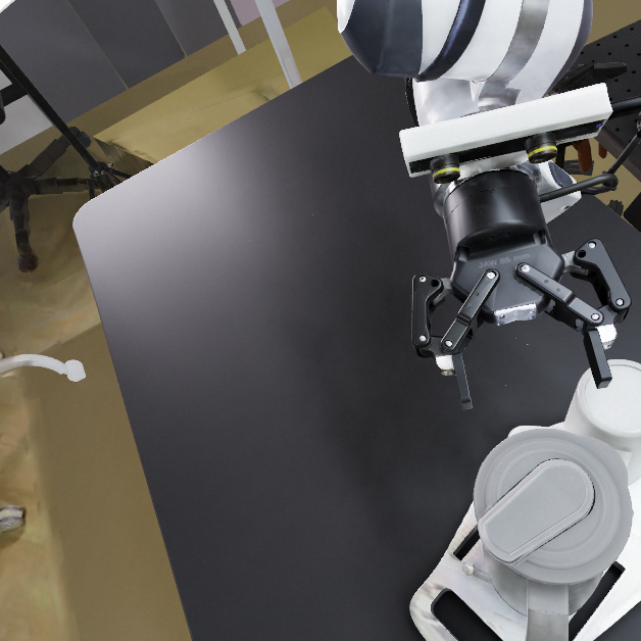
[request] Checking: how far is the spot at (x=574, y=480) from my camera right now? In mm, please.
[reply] 295
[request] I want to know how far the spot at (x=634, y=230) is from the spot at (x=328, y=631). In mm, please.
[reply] 587
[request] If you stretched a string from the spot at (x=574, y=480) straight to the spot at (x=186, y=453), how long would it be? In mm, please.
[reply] 509
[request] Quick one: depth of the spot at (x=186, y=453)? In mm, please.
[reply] 693
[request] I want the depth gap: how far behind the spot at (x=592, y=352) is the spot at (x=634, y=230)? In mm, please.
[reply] 308
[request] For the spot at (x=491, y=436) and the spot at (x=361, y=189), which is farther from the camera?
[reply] spot at (x=361, y=189)
